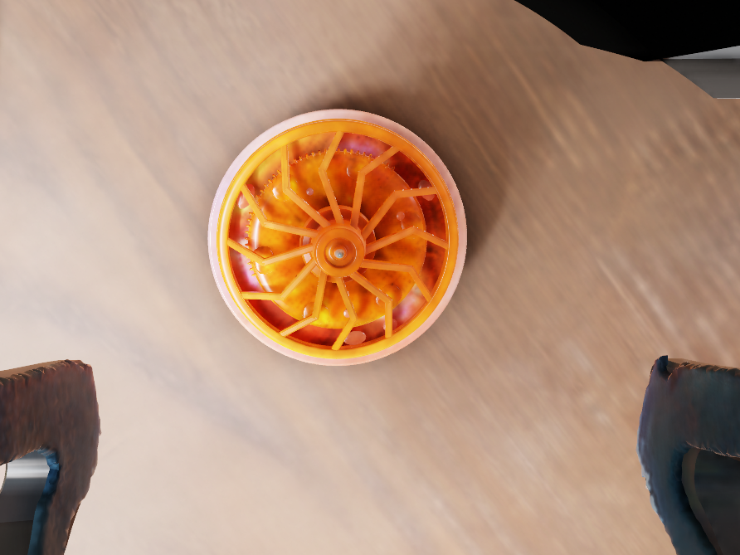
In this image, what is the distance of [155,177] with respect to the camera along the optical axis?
170 millimetres

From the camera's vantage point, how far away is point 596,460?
0.190 metres

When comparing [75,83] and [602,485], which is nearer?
[75,83]

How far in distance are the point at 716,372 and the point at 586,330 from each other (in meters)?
0.097

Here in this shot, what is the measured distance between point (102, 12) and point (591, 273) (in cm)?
12.3

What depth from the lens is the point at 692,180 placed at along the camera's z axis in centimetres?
17.9

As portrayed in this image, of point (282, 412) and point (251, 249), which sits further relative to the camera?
point (282, 412)

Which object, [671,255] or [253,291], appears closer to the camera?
[253,291]

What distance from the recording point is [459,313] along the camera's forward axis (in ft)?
0.593

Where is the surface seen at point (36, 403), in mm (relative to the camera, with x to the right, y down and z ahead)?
(-35, 13, 79)

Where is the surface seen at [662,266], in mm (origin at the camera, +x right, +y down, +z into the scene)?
(67, -2, 182)

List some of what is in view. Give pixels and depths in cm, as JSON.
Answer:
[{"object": "round orange toy", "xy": [296, 236], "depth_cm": 15.1}]

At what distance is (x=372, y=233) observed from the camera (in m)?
0.148

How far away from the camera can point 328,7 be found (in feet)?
0.543

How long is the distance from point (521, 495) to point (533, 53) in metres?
0.104

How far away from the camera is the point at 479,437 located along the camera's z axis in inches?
7.37

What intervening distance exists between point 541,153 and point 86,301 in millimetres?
109

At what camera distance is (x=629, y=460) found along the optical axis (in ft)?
0.627
